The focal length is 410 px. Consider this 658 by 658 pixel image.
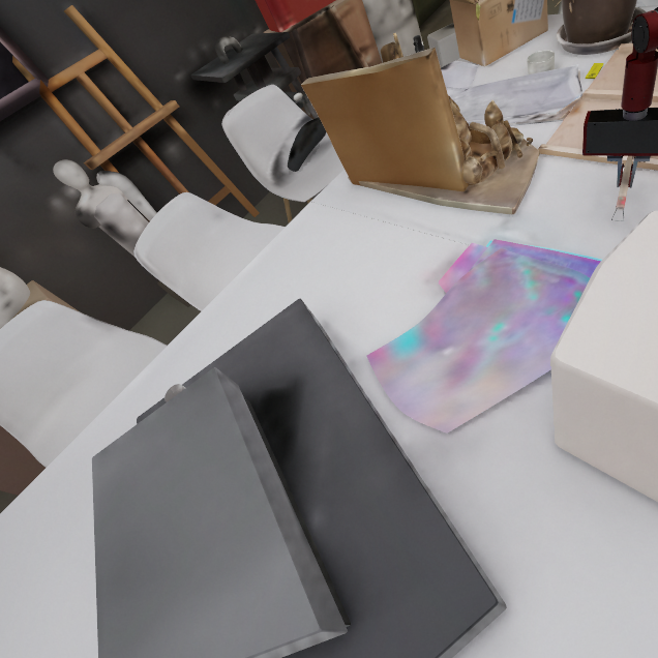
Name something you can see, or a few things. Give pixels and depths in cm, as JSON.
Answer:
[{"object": "potted dried plant", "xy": [598, 5], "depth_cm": 99.9}, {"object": "brown sculpted model", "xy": [407, 142], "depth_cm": 94.1}, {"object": "grey box", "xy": [247, 592], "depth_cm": 51.1}]

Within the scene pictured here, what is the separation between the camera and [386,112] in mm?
893

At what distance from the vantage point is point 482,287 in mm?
802

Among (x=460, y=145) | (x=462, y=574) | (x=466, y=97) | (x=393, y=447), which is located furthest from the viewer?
(x=466, y=97)

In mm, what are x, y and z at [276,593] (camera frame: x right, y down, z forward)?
(-50, 278, 496)

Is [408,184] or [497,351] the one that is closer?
[497,351]

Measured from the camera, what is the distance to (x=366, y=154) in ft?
3.498

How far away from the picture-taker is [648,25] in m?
0.491

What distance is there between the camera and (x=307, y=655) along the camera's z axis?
557mm

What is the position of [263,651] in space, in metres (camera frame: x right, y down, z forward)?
(-0.060, 0.317, 0.474)

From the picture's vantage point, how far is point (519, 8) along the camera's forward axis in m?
1.209

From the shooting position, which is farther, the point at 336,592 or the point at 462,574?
the point at 336,592

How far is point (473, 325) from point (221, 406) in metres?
0.466

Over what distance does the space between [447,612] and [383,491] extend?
0.153m

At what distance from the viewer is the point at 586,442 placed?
532 mm

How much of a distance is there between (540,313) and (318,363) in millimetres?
425

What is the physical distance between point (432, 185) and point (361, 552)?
0.839 meters

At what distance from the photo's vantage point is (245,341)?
2.950 ft
